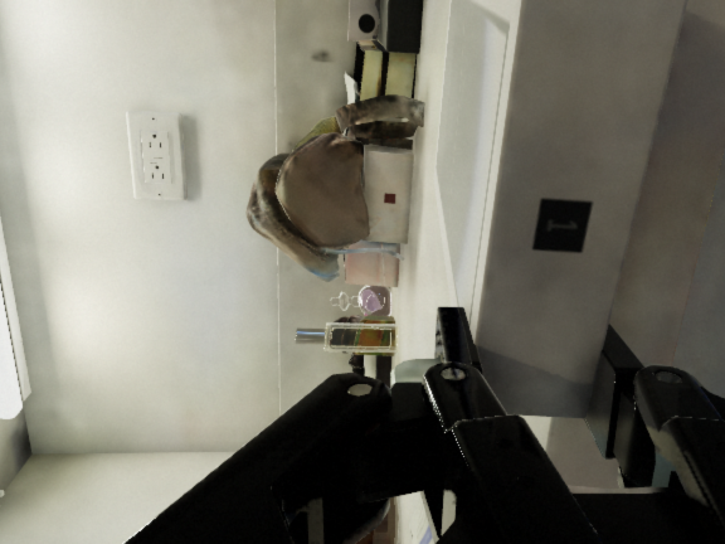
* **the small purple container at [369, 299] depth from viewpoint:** 32.4 in.
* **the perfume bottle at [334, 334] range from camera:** 28.6 in.
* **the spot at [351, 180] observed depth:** 24.0 in.
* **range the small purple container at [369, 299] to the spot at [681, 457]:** 28.8 in.
